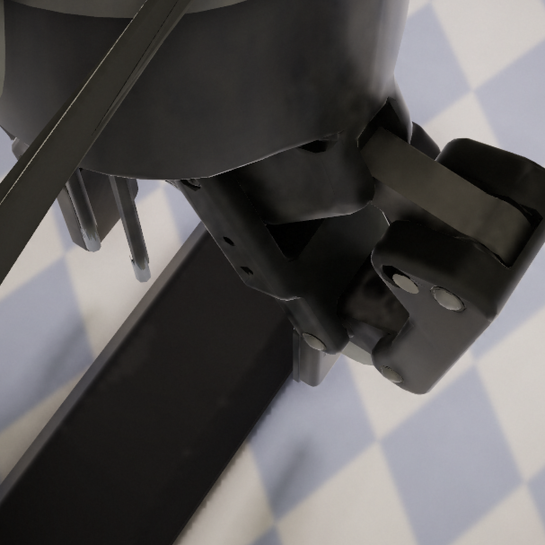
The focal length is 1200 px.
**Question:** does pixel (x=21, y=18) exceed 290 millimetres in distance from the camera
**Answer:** No.

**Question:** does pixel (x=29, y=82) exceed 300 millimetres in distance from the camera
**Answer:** No.

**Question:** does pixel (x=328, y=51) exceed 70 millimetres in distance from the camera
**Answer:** Yes.

